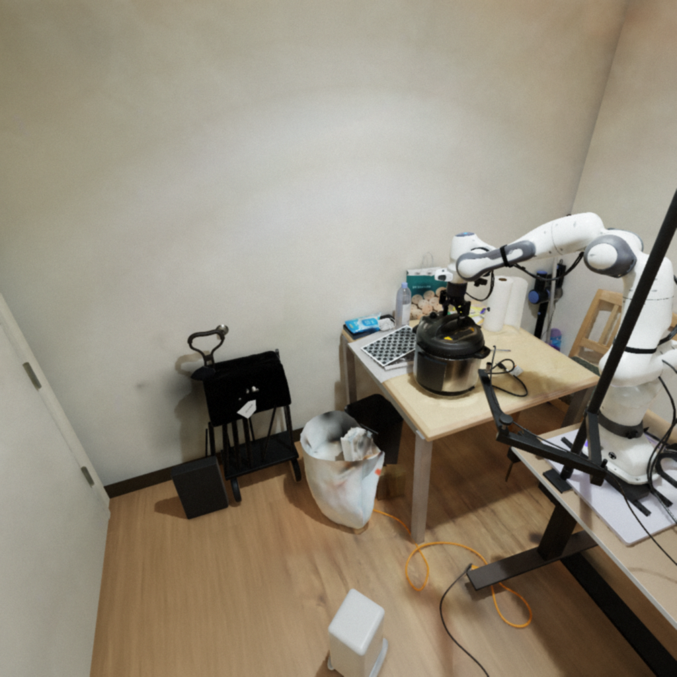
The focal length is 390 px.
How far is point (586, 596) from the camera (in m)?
1.697
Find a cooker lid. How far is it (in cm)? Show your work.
Location: (463, 340)
Edge pixels: (416, 331), (483, 335)
Apparent size = √((483 - 416)² + (335 - 331)²) = 67 px
True size ≈ 26.2 cm
Depth = focal length × true size / apparent size = 390 × 26.2 / 67 = 152.5 cm
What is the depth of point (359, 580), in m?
1.781
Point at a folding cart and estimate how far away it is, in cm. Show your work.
Location: (225, 387)
Edge pixels: (209, 419), (290, 398)
Apparent size = √((290 - 209)² + (419 - 398)²) = 84 px
True size ≈ 40.6 cm
Depth = focal length × true size / apparent size = 390 × 40.6 / 84 = 188.5 cm
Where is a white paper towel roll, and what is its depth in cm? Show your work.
Location: (500, 305)
Edge pixels: (500, 331), (510, 276)
Apparent size = √((510 - 500)² + (331 - 276)²) = 56 px
True size ≈ 29.4 cm
Depth = focal length × true size / apparent size = 390 × 29.4 / 56 = 204.8 cm
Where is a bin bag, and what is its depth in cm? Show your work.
Location: (342, 490)
Edge pixels: (326, 516), (349, 415)
Apparent size = √((349 - 326)² + (516 - 415)²) = 104 px
True size ≈ 52.8 cm
Depth = focal length × true size / apparent size = 390 × 52.8 / 104 = 198.0 cm
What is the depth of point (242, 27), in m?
1.409
